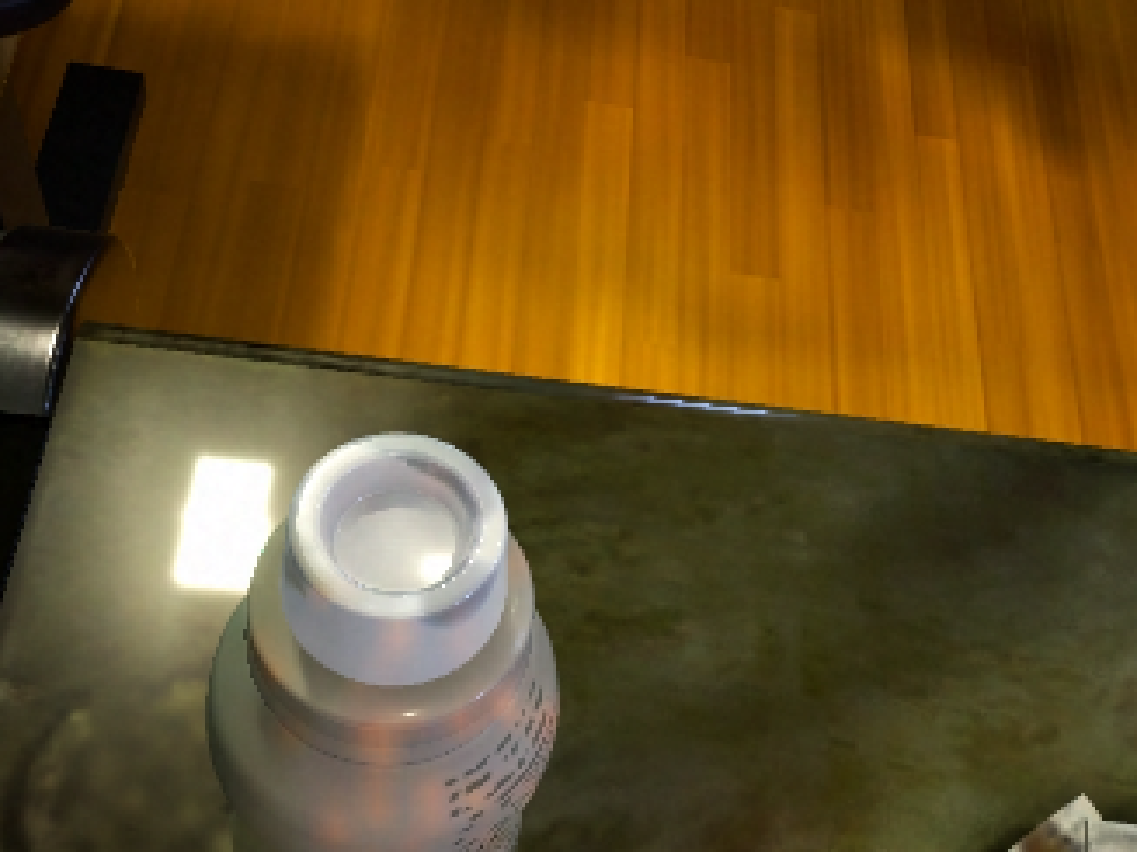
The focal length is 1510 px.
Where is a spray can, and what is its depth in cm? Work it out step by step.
Position in the image: (318, 843)
Endpoints: (216, 773), (533, 792)
Apparent size = sqrt((533 - 216)^2 + (792 - 773)^2) = 318 px
True size ≈ 4.6 cm
Depth = focal length * true size / apparent size = 1510 * 4.6 / 318 = 21.8 cm
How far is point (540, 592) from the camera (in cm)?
40.8
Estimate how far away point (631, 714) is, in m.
0.397
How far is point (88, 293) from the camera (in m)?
0.423
